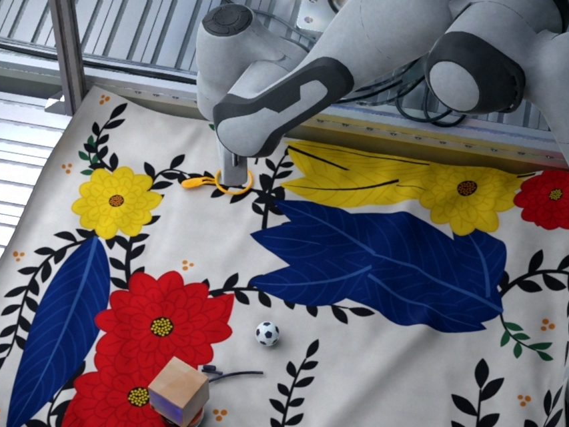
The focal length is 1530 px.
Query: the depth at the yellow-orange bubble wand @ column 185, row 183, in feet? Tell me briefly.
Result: 7.8 ft or so.
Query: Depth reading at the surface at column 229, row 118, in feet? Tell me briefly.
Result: Maybe 6.7 ft.
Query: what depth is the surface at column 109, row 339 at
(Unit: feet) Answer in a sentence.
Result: The camera is 7.3 ft from the surface at column 109, row 339.
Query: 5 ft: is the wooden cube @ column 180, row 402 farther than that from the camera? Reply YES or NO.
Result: YES
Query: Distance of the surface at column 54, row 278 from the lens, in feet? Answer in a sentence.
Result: The depth is 7.5 ft.
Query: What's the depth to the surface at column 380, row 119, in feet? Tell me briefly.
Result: Close to 7.8 ft.
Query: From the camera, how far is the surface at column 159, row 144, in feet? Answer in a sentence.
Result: It's 8.0 ft away.
